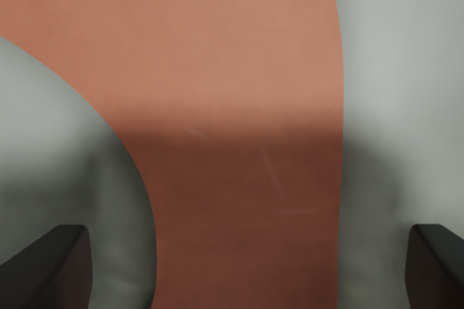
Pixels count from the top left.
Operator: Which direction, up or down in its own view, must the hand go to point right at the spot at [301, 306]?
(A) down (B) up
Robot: (A)
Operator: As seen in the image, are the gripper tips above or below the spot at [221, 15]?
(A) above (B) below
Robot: (B)
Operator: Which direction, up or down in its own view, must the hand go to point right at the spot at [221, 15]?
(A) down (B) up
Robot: (B)
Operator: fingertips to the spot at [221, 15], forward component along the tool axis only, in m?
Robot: 0.007 m
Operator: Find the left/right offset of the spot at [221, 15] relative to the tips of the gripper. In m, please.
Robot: left by 0.004 m
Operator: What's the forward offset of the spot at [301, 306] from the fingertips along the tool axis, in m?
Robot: 0.006 m
